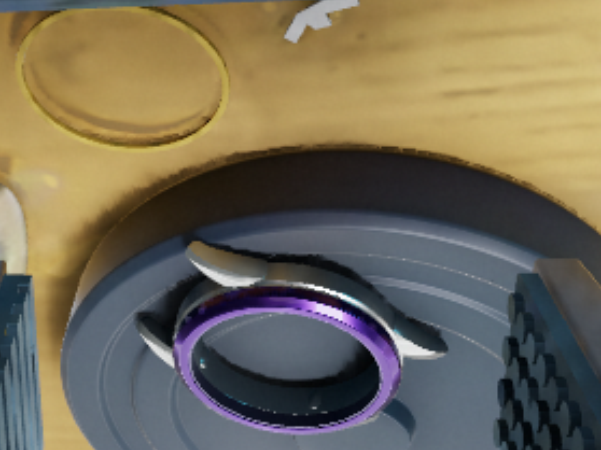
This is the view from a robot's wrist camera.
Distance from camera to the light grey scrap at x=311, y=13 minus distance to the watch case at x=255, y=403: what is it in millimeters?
About -36 millimeters.

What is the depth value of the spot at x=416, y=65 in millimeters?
About 188 millimeters.

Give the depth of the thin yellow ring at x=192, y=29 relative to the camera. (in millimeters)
Looks like 183 millimeters.

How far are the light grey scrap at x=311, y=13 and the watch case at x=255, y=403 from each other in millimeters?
It's about 74 millimeters.

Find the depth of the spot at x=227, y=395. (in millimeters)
Estimated at 214 millimeters.

